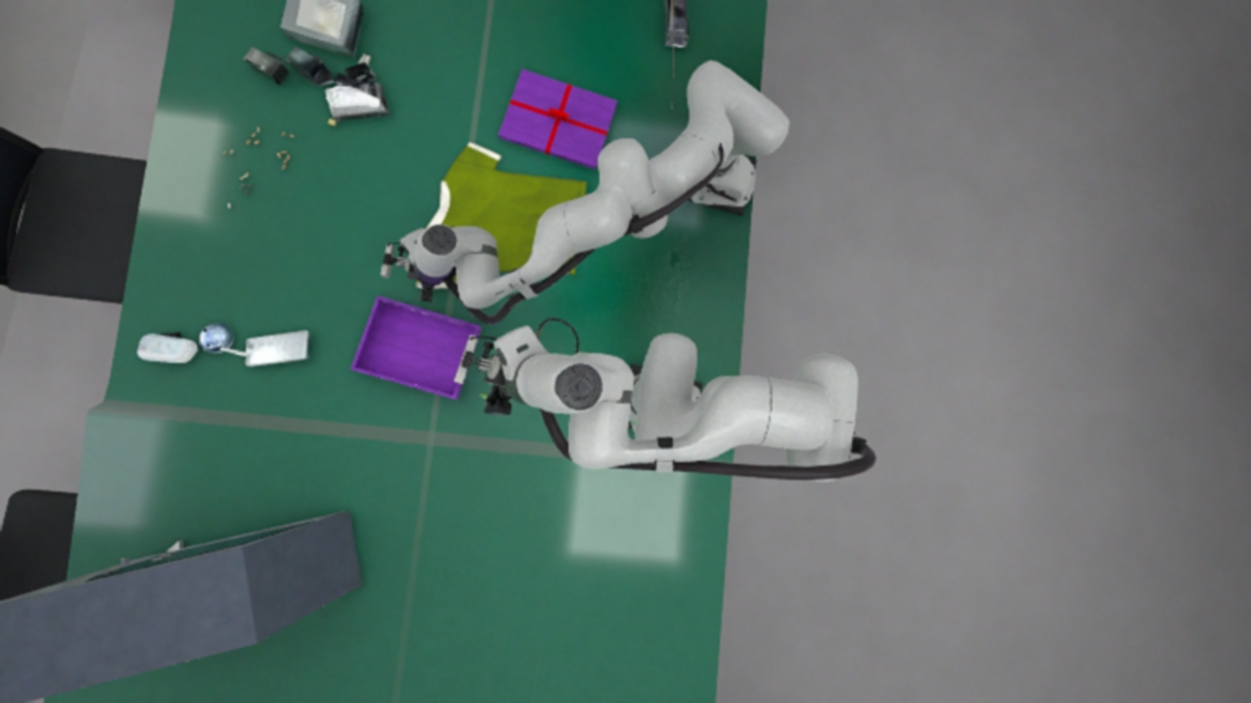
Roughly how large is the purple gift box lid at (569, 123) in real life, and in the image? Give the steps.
Actual size ≈ 28.6 cm
Edges: (509, 103), (605, 135)
Size in the image = √((605 - 509)² + (135 - 103)²) = 101 px
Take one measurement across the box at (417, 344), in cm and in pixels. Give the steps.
Actual size ≈ 20.7 cm
Edges: (405, 385), (427, 310)
Size in the image = √((427 - 405)² + (385 - 310)²) = 78 px
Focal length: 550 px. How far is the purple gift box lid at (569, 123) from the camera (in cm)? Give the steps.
Distance = focal length · actual size / size in the image = 550 · 28.6 / 101 = 155.7 cm
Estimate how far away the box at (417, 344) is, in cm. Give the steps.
Distance = focal length · actual size / size in the image = 550 · 20.7 / 78 = 146.0 cm
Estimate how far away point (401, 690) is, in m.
1.362
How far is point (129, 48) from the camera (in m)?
2.242
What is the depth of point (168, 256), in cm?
143.8
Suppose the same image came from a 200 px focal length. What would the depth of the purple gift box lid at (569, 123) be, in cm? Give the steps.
Distance = focal length · actual size / size in the image = 200 · 28.6 / 101 = 56.6 cm
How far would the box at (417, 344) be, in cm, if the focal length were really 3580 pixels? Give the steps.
Distance = focal length · actual size / size in the image = 3580 · 20.7 / 78 = 950.1 cm
